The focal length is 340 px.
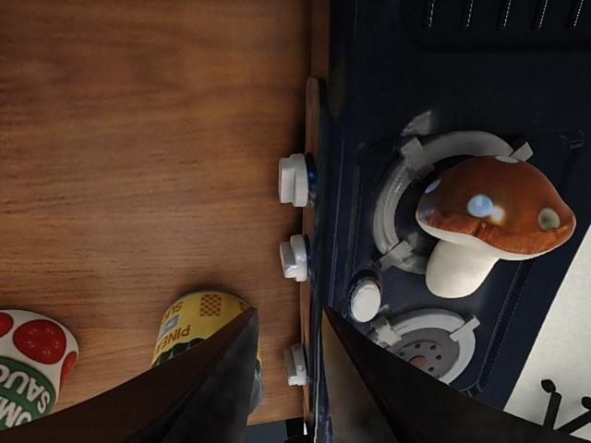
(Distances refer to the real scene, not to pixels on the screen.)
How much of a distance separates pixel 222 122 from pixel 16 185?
112 millimetres

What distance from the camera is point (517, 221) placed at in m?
0.12

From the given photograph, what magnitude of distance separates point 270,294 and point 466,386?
16.4 cm

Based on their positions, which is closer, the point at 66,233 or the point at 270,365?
the point at 66,233

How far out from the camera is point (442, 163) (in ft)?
0.52

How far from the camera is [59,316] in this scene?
0.714 ft

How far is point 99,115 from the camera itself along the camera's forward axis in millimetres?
167

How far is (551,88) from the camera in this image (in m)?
0.15

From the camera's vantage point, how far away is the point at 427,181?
0.526ft

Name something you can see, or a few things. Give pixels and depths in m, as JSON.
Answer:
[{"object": "toy mushroom", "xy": [515, 212], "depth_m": 0.118}]

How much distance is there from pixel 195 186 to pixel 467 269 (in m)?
0.14

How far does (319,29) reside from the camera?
0.15 metres

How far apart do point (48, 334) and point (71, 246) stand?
0.196 feet

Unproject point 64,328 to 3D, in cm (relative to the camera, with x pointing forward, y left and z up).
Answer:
(21.9, 15.0, -6.9)

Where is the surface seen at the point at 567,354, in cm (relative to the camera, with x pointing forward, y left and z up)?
(152.8, -123.0, -60.4)

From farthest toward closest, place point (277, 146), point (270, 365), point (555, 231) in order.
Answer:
point (270, 365) > point (277, 146) > point (555, 231)

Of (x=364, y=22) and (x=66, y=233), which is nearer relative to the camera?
(x=364, y=22)

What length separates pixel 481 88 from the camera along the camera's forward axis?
0.14 m
